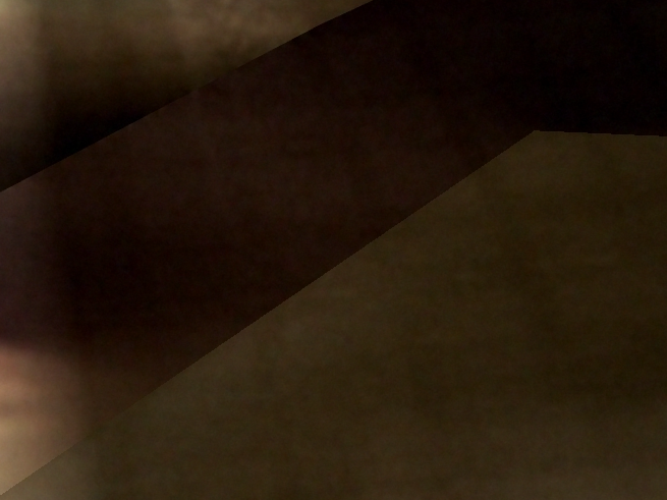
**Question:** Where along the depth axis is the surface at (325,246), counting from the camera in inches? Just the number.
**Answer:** 7.5

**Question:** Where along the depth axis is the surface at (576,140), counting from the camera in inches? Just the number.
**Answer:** 8.4

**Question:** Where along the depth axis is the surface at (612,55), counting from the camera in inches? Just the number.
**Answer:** 9.0

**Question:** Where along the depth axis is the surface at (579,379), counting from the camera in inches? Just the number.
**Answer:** 6.6

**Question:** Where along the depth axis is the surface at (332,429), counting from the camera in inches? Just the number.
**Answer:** 6.4

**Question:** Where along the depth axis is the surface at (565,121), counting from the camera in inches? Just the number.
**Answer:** 8.5

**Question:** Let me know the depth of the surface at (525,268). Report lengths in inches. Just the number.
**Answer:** 7.3

